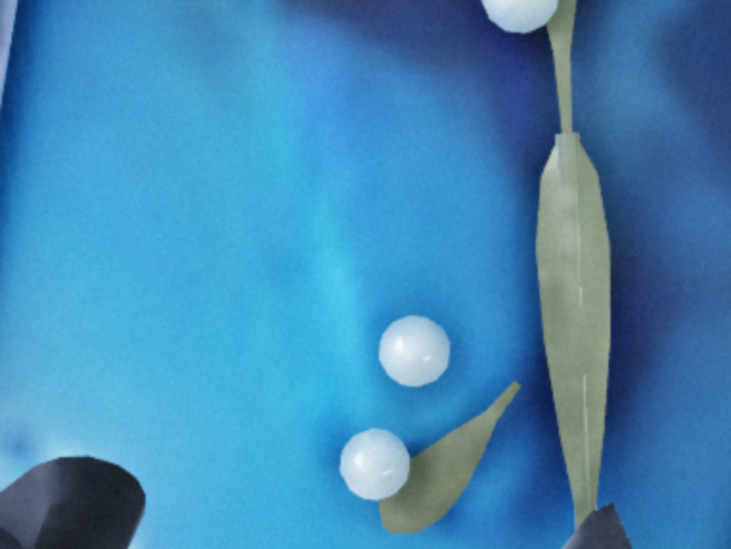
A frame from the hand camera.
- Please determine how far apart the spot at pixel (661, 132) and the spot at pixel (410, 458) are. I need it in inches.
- 2.3 inches
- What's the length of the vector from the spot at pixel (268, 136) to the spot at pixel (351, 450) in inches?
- 1.8 inches
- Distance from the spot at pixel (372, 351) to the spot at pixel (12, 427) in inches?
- 2.1 inches
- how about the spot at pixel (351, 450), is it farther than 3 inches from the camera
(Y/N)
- Y
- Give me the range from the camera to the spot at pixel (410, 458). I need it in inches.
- 6.6 inches
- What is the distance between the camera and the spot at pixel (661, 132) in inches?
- 6.1 inches
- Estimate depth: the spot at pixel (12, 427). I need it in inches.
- 6.7 inches
